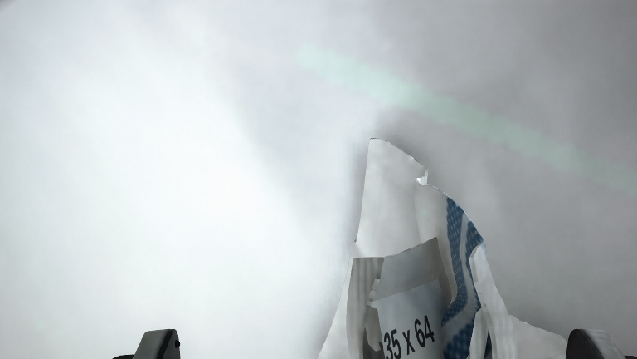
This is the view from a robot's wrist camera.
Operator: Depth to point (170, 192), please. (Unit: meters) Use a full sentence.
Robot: Point (170, 192) lies at roughly 0.223 meters from the camera.
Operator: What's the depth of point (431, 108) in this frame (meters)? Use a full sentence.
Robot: The range from the camera to point (431, 108) is 0.212 meters.
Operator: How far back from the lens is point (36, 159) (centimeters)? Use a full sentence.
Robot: The distance from the camera to point (36, 159) is 22.0 centimeters.
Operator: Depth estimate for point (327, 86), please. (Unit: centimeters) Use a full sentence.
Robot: Point (327, 86) is at a depth of 21.0 centimeters.
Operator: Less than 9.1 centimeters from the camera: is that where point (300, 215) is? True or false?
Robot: False.
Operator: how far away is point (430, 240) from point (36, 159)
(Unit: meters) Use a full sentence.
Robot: The real-world distance between point (36, 159) and point (430, 240) is approximately 0.123 meters.
